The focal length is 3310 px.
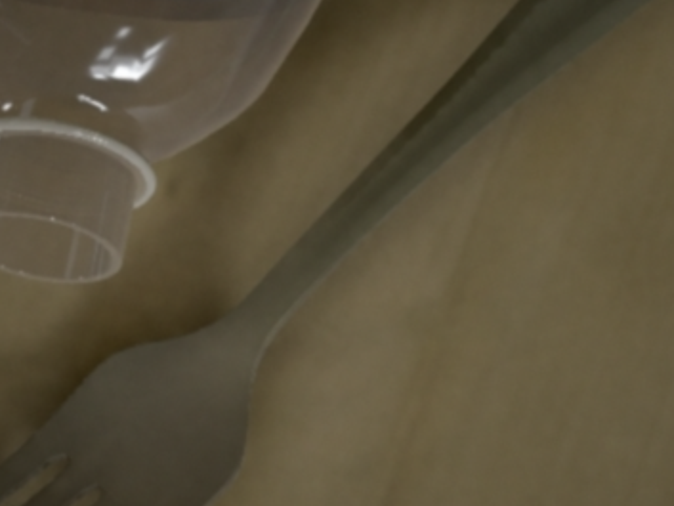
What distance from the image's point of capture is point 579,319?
505 mm

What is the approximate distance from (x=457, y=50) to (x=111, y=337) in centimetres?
7.2

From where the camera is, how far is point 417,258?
20.04 inches

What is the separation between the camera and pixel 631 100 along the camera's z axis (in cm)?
51.9

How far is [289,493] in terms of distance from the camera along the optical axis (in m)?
0.495

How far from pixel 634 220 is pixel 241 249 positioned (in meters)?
0.061

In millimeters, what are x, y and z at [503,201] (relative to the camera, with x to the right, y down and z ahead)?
(26, -8, 512)

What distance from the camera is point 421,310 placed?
506mm

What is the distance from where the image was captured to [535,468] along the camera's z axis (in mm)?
495

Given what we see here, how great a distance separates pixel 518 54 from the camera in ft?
1.678

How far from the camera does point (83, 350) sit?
1.654 feet

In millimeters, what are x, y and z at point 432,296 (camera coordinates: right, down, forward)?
(15, 7, 506)

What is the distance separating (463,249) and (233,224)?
0.117 ft
